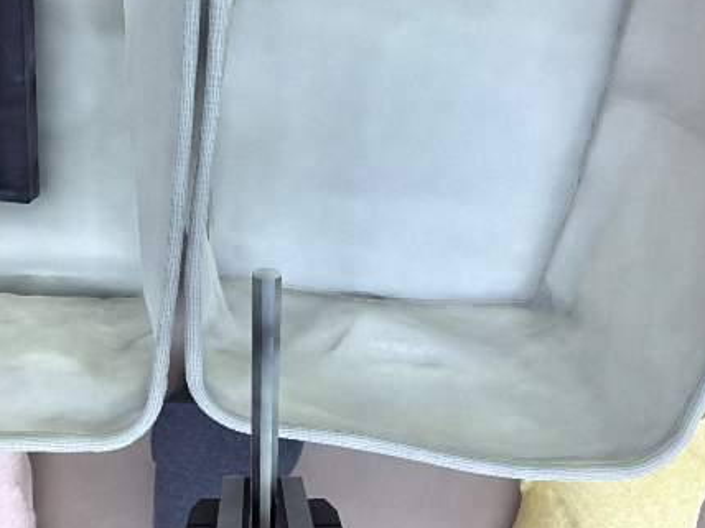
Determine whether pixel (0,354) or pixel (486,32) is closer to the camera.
pixel (0,354)
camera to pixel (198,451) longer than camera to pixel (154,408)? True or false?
true
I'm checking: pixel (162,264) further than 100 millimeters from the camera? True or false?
true
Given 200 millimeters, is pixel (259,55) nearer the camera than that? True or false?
false
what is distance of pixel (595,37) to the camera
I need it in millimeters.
350 millimeters
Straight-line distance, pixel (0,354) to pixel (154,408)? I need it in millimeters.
93 millimeters
